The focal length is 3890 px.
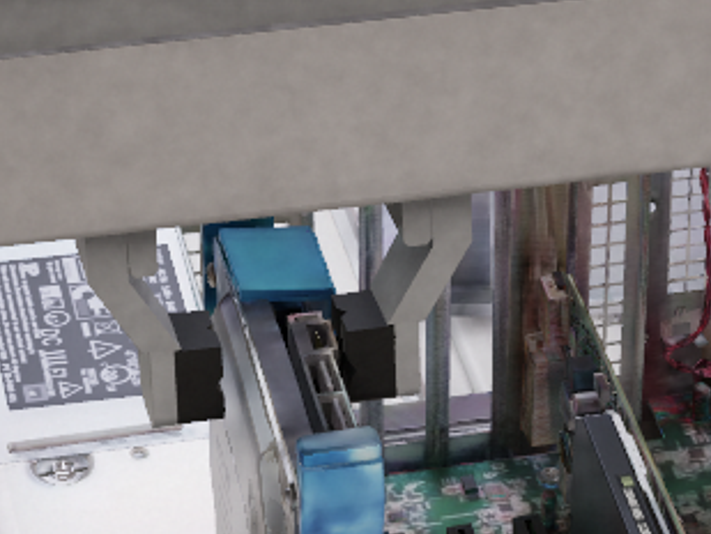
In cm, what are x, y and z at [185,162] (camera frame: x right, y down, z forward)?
(-3.2, -2.0, 73.3)

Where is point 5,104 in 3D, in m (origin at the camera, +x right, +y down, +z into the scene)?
(-0.065, -0.030, 0.721)

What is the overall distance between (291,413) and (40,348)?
252 millimetres

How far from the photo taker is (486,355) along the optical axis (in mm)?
1274

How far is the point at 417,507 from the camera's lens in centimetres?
117.5

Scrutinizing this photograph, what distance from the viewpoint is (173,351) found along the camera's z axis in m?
0.759

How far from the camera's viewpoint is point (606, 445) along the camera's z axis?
1.083 m

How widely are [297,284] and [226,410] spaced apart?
31 millimetres

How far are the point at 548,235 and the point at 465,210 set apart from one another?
393 millimetres

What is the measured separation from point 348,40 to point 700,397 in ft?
1.613

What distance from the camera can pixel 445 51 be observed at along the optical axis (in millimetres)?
734

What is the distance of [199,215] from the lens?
0.739 metres

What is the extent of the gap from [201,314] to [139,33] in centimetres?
7.4

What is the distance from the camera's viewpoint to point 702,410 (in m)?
1.205

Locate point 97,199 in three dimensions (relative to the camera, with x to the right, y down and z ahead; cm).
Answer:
(-4.8, -1.3, 73.2)

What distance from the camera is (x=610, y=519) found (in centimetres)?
107.0

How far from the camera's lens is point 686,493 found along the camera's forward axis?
1178 millimetres
